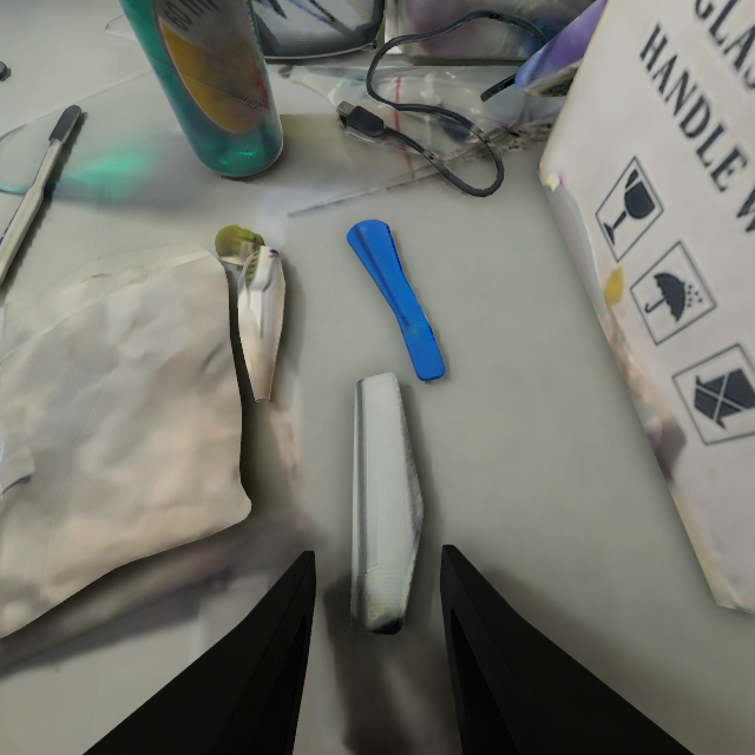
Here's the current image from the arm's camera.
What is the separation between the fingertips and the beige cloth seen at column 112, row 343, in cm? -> Approximately 11.3 cm.
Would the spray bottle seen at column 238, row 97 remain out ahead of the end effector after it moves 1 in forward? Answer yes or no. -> Yes.
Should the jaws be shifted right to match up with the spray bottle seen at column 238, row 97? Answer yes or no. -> No.
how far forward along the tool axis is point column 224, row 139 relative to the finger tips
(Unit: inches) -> Approximately 3.4 in.
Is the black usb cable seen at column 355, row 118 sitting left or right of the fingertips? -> Left.
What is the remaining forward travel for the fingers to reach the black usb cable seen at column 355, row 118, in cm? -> Approximately 11.6 cm.
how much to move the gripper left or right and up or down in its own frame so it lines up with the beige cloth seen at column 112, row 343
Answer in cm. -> Left: 9.0 cm / up: 5.2 cm.
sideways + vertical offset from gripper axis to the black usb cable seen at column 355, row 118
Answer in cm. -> Left: 1.0 cm / up: 13.7 cm.
